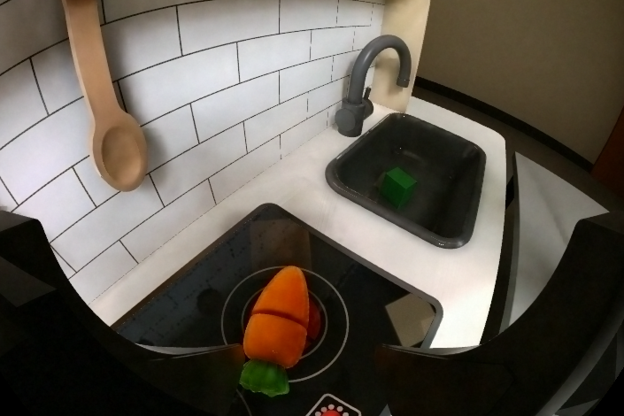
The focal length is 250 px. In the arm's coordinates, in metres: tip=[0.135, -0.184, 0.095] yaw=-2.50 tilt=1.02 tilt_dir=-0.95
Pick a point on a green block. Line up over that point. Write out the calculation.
Green block: pixel (404, 184)
Going straight down, the gripper lands at: (306, 364)
Error right in the image ≈ 0.124 m
Error up in the image ≈ 0.207 m
Image right, in the arm's axes = (cos(yaw), sin(yaw)) = (cos(-2.50), sin(-2.50)) = (-0.801, -0.598)
Image up, in the arm's axes = (-sin(yaw), cos(yaw)) = (0.598, -0.801)
Move = error right × image right + error up × image up = 0.124 × (-0.801, -0.598) + 0.207 × (0.598, -0.801) = (0.024, -0.240) m
Target = tip + move = (0.135, -0.184) + (0.024, -0.240) = (0.159, -0.424) m
Distance to move = √(0.024² + (-0.240)²) = 0.241 m
Lined up to begin with (within 0.02 m)? 0.241 ≥ 0.02, so no
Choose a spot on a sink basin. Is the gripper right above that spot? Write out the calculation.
Sink basin: pixel (421, 153)
Going straight down, the gripper lands at: (306, 364)
Error right in the image ≈ 0.198 m
Error up in the image ≈ 0.317 m
Image right, in the arm's axes = (cos(yaw), sin(yaw)) = (cos(-2.50), sin(-2.50)) = (-0.801, -0.598)
Image up, in the arm's axes = (-sin(yaw), cos(yaw)) = (0.598, -0.801)
Move = error right × image right + error up × image up = 0.198 × (-0.801, -0.598) + 0.317 × (0.598, -0.801) = (0.031, -0.372) m
Target = tip + move = (0.135, -0.184) + (0.031, -0.372) = (0.166, -0.556) m
Distance to move = √(0.031² + (-0.372)²) = 0.373 m
Lined up (within 0.02 m)? 0.373 ≥ 0.02, so no
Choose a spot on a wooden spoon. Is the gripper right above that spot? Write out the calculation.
Wooden spoon: pixel (127, 167)
Going straight down, the gripper lands at: (306, 364)
Error right in the image ≈ -0.111 m
Error up in the image ≈ 0.075 m
Image right, in the arm's axes = (cos(yaw), sin(yaw)) = (cos(-2.50), sin(-2.50)) = (-0.801, -0.598)
Image up, in the arm's axes = (-sin(yaw), cos(yaw)) = (0.598, -0.801)
Move = error right × image right + error up × image up = -0.111 × (-0.801, -0.598) + 0.075 × (0.598, -0.801) = (0.134, 0.006) m
Target = tip + move = (0.135, -0.184) + (0.134, 0.006) = (0.269, -0.178) m
Distance to move = √(0.134² + 0.006²) = 0.134 m
Lined up (within 0.02 m)? 0.134 ≥ 0.02, so no
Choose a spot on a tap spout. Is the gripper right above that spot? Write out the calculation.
Tap spout: pixel (381, 42)
Going straight down, the gripper lands at: (306, 364)
Error right in the image ≈ 0.086 m
Error up in the image ≈ 0.307 m
Image right, in the arm's axes = (cos(yaw), sin(yaw)) = (cos(-2.50), sin(-2.50)) = (-0.801, -0.598)
Image up, in the arm's axes = (-sin(yaw), cos(yaw)) = (0.598, -0.801)
Move = error right × image right + error up × image up = 0.086 × (-0.801, -0.598) + 0.307 × (0.598, -0.801) = (0.115, -0.297) m
Target = tip + move = (0.135, -0.184) + (0.115, -0.297) = (0.250, -0.481) m
Distance to move = √(0.115² + (-0.297)²) = 0.318 m
Lined up (within 0.02 m)? 0.318 ≥ 0.02, so no
